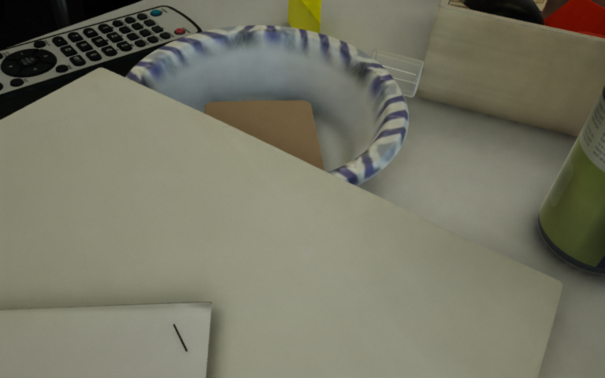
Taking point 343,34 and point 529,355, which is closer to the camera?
point 529,355

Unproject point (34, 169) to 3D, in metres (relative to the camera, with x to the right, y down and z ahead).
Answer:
(-0.110, -0.008, 0.219)

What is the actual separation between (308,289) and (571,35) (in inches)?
8.38

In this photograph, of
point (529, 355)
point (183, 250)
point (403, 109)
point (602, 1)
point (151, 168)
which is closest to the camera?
point (529, 355)

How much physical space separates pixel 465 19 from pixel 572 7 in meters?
0.123

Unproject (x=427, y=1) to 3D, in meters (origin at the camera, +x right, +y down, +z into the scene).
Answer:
(0.105, -0.158, 0.450)

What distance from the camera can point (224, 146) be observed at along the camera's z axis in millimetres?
240

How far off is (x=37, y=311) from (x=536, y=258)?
21.4 cm

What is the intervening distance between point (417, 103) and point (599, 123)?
13.7 centimetres

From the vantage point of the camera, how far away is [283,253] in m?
0.197

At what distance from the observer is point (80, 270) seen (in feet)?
0.608

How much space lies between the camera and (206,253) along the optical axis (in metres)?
0.194

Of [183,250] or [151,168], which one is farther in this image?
[151,168]

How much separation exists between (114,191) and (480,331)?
0.147m

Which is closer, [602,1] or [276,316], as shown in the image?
[276,316]

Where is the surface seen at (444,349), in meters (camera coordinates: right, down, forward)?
(0.046, 0.052, 0.174)

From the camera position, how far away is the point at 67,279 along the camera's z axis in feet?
0.599

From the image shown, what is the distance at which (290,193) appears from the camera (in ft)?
0.726

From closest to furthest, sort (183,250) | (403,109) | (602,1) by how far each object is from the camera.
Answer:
1. (183,250)
2. (403,109)
3. (602,1)

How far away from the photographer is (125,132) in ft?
0.790

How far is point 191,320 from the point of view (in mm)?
167

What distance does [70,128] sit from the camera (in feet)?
0.786

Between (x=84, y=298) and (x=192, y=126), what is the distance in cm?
9.9
